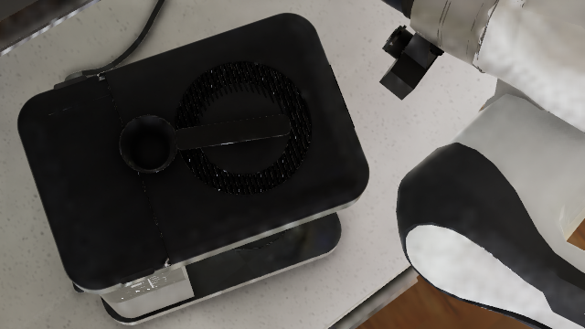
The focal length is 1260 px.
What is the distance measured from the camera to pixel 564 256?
731 millimetres

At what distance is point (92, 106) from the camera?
3.393 feet

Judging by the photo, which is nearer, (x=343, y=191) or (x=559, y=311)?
(x=559, y=311)

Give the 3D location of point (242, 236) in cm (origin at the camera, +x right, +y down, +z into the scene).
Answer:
(-4.0, 5.8, 102.2)

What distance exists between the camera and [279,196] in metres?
1.026

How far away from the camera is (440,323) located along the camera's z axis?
89.20 inches

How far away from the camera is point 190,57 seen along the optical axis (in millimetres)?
1048

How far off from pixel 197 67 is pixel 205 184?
9.9 cm

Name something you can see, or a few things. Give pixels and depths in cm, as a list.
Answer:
- black coffee scoop (152, 148): 102.2 cm

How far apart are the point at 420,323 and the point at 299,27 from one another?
1.290 metres

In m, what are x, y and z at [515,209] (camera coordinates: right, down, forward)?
(0.130, 0.026, 0.731)

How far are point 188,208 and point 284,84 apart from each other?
0.132m

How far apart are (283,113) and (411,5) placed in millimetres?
275

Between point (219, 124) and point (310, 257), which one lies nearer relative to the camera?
point (219, 124)

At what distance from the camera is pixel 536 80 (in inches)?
28.94

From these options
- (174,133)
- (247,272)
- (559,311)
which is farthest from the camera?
(247,272)

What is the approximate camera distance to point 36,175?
102.3 cm

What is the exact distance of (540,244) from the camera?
2.394ft
